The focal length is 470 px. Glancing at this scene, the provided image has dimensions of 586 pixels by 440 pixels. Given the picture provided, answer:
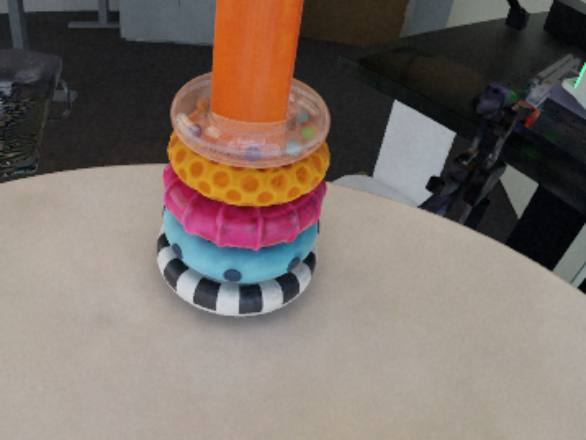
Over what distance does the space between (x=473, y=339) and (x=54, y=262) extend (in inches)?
11.42

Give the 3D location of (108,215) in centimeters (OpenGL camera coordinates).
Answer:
(-13.8, 0.5, -33.6)

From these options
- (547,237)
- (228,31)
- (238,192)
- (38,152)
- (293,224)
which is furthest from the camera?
(38,152)

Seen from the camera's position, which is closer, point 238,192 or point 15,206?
point 238,192

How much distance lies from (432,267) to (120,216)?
236mm

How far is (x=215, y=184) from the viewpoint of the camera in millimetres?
225

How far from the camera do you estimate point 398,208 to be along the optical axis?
38.9 cm

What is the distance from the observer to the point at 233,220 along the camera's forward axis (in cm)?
23.7

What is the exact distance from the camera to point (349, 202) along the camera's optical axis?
0.386 meters

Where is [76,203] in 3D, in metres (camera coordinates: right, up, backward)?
(-0.168, 0.014, -0.340)

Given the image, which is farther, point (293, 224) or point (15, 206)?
point (15, 206)

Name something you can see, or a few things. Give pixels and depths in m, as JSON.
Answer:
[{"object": "clear ring", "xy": [300, 130], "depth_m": 0.220}, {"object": "orange cylinder", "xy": [256, 22], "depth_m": 0.192}]

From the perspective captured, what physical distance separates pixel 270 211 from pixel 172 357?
10.2 cm

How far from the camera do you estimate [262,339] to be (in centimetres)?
27.5

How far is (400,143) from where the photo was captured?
1387 millimetres

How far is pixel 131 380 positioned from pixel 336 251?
17.0cm

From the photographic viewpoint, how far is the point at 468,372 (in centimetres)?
27.5

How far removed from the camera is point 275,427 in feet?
0.765
